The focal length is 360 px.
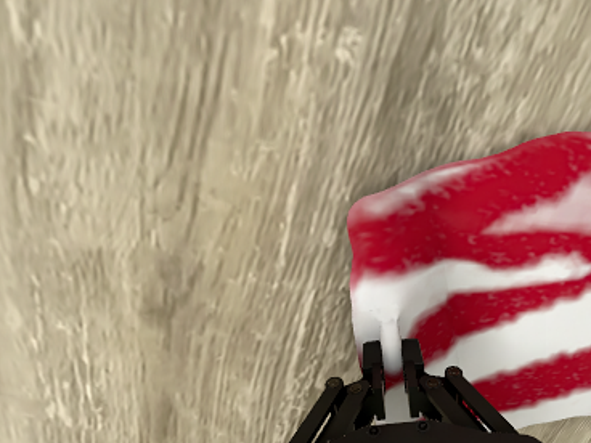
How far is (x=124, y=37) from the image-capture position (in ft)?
0.598

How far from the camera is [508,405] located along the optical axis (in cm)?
21.0

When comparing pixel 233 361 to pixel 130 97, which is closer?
pixel 130 97

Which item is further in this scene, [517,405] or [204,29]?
[517,405]

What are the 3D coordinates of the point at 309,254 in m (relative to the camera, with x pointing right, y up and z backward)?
(0.012, -0.020, -0.204)

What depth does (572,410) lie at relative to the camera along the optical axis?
0.667ft

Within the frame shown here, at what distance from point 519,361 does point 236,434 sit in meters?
0.203

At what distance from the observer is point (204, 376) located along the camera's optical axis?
251mm

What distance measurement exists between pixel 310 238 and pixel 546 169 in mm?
125

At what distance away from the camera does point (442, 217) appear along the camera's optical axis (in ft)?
0.551

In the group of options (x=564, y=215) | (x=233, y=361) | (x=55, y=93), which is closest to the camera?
(x=564, y=215)

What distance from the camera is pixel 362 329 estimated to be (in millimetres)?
168

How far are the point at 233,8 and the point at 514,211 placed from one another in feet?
0.510

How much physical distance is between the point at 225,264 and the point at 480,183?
0.143 meters

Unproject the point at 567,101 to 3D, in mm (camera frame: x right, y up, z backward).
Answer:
(130, 57, -150)

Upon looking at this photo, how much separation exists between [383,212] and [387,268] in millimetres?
27

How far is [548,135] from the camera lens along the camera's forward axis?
0.151 m

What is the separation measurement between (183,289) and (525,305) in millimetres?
197

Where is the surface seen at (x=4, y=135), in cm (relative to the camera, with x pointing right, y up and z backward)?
(-12.4, 3.7, -21.0)

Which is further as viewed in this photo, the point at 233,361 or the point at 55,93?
the point at 233,361

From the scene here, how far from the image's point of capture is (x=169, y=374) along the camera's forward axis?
255 millimetres

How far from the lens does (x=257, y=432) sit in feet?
0.869

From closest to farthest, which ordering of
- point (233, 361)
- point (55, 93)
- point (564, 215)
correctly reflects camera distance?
point (564, 215)
point (55, 93)
point (233, 361)
